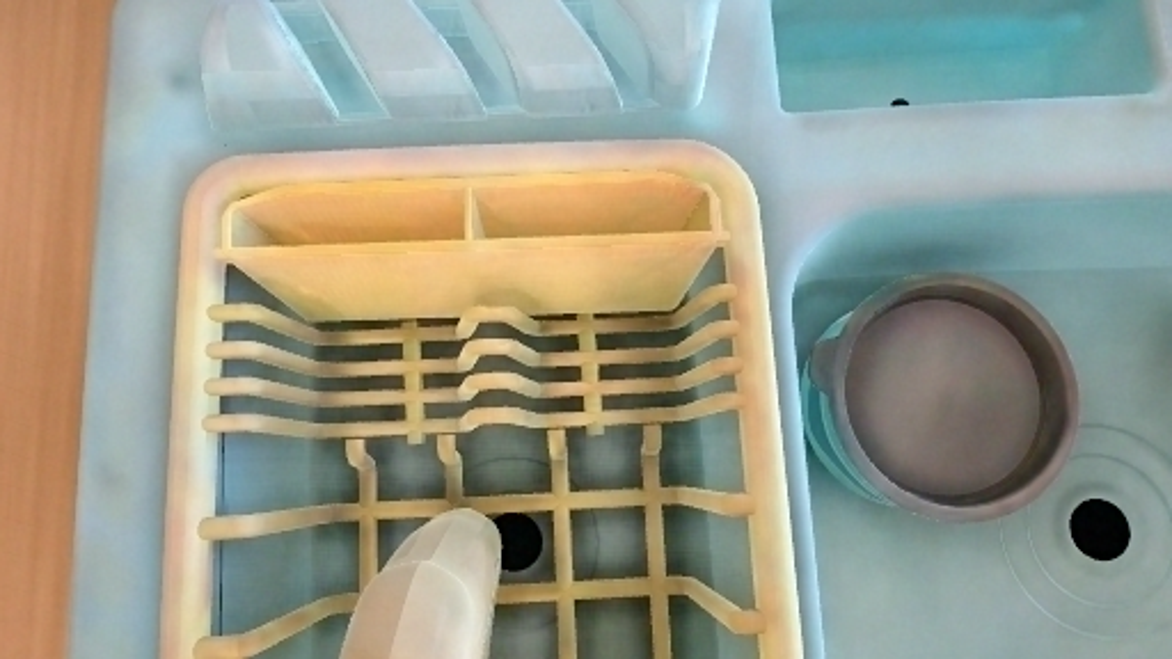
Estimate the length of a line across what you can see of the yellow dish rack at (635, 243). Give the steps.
True size ≈ 13.0 cm
Edge pixels: (172, 399), (777, 399)
Size in pixels = 777 − 172 = 605 px
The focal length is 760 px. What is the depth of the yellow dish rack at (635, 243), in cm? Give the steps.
Depth = focal length × true size / size in pixels = 760 × 13.0 / 605 = 16.3 cm
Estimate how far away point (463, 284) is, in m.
0.187
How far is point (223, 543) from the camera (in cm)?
17.1
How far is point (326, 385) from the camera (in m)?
0.225
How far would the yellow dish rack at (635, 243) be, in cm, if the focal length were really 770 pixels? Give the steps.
Depth = focal length × true size / size in pixels = 770 × 13.0 / 605 = 16.5 cm
